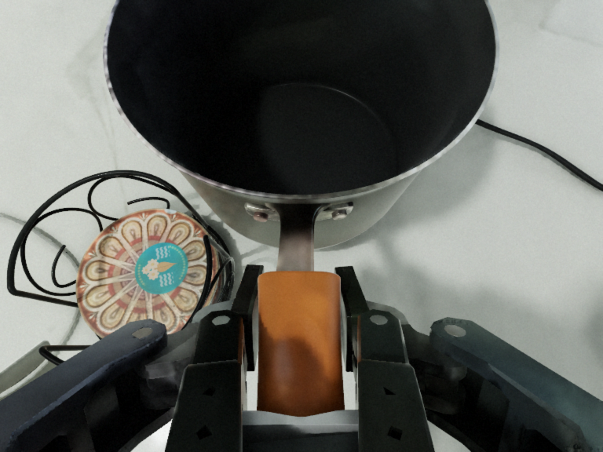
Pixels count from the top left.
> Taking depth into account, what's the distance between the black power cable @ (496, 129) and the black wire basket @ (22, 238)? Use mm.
Close to 362 millimetres.
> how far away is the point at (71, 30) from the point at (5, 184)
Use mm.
Roughly 188 millimetres in a straight line.
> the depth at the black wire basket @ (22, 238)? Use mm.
Looks like 200 millimetres.
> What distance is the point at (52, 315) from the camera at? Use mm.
The depth is 266 millimetres.
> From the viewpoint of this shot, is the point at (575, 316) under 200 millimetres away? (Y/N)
N
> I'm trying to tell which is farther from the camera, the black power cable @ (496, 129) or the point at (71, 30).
The point at (71, 30) sits farther back.
